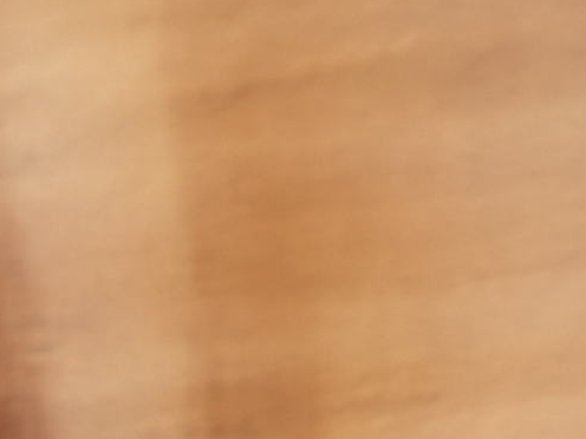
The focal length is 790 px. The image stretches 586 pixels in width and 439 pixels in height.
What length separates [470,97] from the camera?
129 millimetres

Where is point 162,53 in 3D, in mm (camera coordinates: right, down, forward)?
(-21, -26, 123)

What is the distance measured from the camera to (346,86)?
0.127 m

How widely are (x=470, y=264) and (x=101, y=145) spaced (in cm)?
6.6

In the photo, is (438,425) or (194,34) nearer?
(194,34)

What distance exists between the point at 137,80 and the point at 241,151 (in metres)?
0.020

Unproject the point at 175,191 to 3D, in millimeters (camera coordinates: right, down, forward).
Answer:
(-19, -5, 130)

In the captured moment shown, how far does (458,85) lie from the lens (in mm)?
129

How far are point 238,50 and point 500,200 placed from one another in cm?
5.1

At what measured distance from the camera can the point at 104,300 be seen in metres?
0.134

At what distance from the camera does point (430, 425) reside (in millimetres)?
147

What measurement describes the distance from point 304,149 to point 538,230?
44mm

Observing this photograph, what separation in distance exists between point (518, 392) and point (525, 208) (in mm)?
35

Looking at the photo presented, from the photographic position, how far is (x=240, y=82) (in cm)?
12.6

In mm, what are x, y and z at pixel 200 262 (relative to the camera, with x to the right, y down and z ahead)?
(-16, 7, 134)

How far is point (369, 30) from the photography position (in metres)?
0.125

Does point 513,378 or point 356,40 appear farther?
point 513,378

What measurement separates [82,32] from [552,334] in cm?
9.6

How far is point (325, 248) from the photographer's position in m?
0.135

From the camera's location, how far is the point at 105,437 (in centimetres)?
14.2
